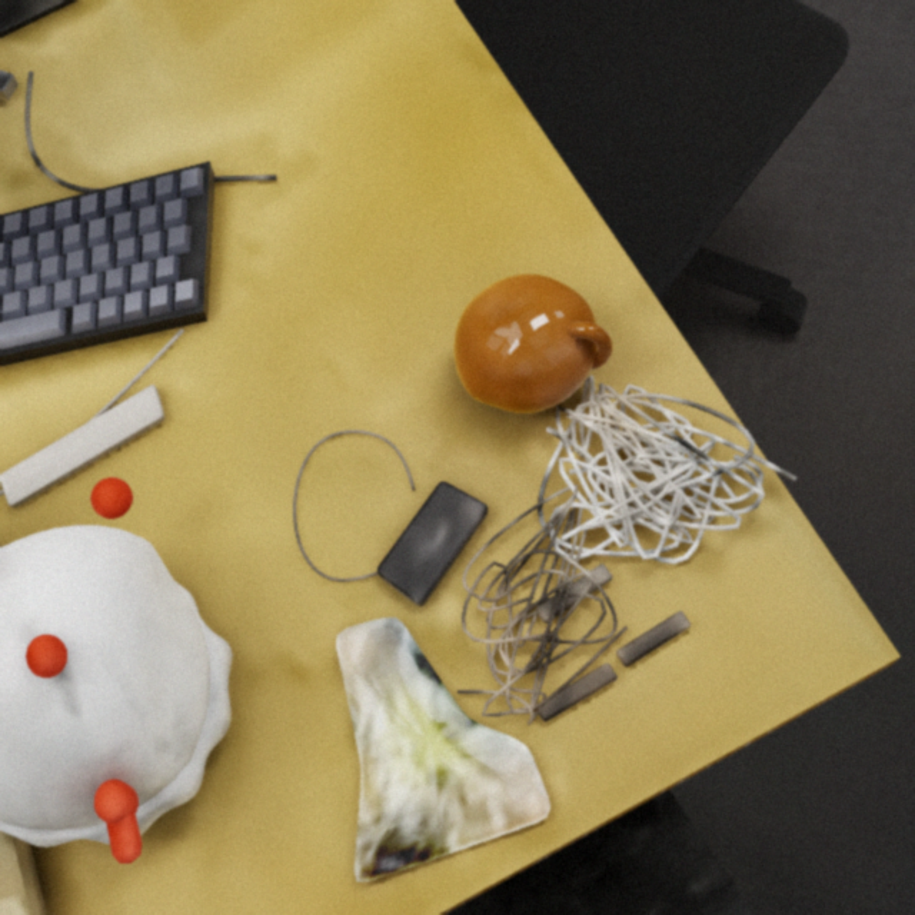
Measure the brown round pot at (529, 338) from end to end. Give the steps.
True span ≈ 11.2 cm
Edges: (463, 385), (587, 303)
Span in pixels = √((587 − 463)² + (385 − 303)²) = 149 px
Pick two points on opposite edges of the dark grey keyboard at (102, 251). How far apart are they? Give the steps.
True span ≈ 12.8 cm
Edges: (90, 191), (122, 340)
Span in pixels = √((122 − 90)² + (340 − 191)²) = 152 px
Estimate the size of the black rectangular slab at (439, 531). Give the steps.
True span ≈ 9.0 cm
Edges: (397, 590), (467, 493)
Span in pixels = √((467 − 397)² + (590 − 493)²) = 120 px
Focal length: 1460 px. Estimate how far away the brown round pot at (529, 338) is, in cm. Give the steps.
Distance = focal length × true span ÷ span in pixels = 1460 × 11.2 ÷ 149 = 109.7 cm
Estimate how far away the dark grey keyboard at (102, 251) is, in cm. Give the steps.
Distance = focal length × true span ÷ span in pixels = 1460 × 12.8 ÷ 152 = 122.9 cm
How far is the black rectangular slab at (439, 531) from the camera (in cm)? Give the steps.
Distance = focal length × true span ÷ span in pixels = 1460 × 9.0 ÷ 120 = 109.5 cm
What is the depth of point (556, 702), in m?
1.042
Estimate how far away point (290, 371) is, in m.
1.155
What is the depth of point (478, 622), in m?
1.075
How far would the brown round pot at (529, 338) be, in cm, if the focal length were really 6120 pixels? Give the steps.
Distance = focal length × true span ÷ span in pixels = 6120 × 11.2 ÷ 149 = 460.0 cm
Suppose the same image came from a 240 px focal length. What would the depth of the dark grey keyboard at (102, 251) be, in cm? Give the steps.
Distance = focal length × true span ÷ span in pixels = 240 × 12.8 ÷ 152 = 20.2 cm
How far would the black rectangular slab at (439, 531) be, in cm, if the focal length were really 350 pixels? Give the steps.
Distance = focal length × true span ÷ span in pixels = 350 × 9.0 ÷ 120 = 26.2 cm
